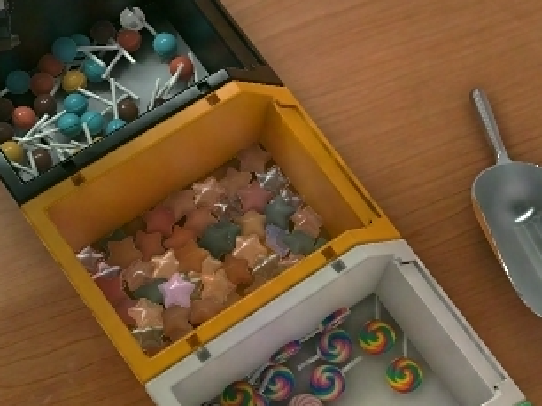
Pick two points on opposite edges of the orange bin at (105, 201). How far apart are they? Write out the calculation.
Physical size ≈ 12.1 cm
Edges: (154, 127), (261, 308)
Apparent size = √((261 - 154)² + (308 - 127)²) = 210 px
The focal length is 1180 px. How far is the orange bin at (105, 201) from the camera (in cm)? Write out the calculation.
Depth = focal length · physical size / apparent size = 1180 · 12.1 / 210 = 68.0 cm
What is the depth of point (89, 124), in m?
0.725
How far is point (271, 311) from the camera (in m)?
0.637
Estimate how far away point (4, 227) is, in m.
0.720
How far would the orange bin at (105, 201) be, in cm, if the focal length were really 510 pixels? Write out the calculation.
Depth = focal length · physical size / apparent size = 510 · 12.1 / 210 = 29.4 cm
